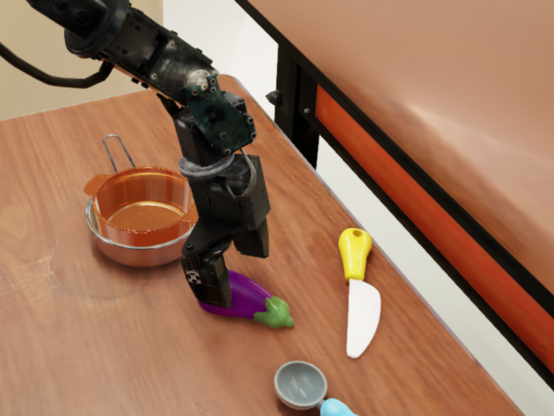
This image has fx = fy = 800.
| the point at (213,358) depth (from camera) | 59.0 centimeters. |
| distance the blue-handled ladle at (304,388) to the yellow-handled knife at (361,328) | 7.2 centimeters. |
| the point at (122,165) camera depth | 76.2 centimeters. |
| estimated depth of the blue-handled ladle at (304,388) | 57.0 centimeters. |
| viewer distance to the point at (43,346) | 59.2 centimeters. |
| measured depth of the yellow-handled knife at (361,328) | 61.4 centimeters. |
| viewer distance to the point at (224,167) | 54.5 centimeters. |
